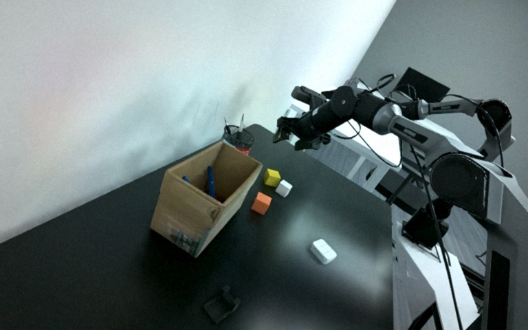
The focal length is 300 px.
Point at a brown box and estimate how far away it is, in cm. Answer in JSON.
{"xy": [194, 229], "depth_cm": 50.2}
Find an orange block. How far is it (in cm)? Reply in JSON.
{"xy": [256, 205], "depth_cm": 71.5}
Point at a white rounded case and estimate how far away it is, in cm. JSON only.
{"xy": [323, 250], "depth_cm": 67.9}
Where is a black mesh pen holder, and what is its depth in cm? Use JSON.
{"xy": [246, 150], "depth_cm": 78.9}
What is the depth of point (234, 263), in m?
0.560
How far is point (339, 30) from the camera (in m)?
1.798
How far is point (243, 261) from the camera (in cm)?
57.4
